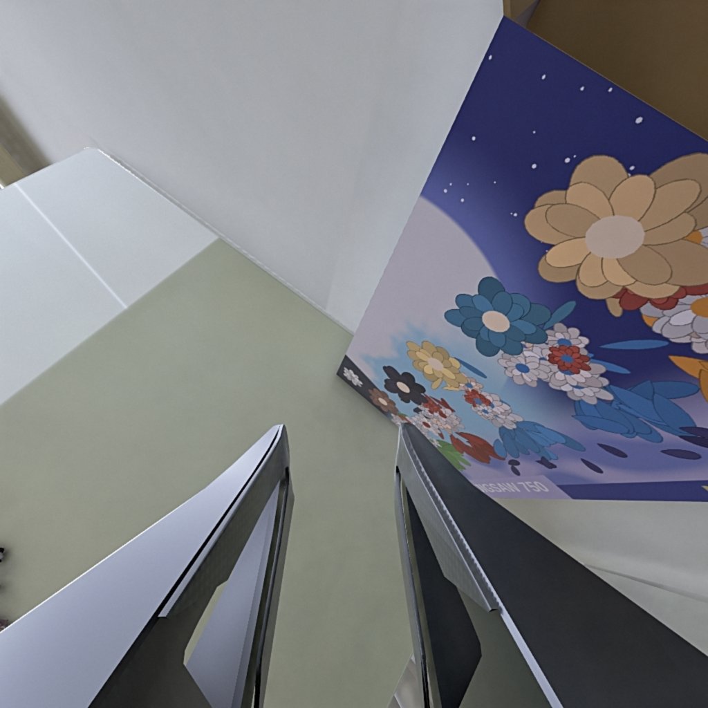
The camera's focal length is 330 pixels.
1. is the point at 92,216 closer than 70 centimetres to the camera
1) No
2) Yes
2)
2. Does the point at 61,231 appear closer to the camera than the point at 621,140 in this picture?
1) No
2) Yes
1)
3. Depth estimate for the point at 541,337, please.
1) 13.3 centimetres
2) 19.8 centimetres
2)
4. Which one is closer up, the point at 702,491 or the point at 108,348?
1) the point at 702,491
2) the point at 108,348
1)
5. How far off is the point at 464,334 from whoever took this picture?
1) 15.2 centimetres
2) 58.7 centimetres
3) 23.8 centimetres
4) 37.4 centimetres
3)
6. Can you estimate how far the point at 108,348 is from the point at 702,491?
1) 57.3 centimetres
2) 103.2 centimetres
1)
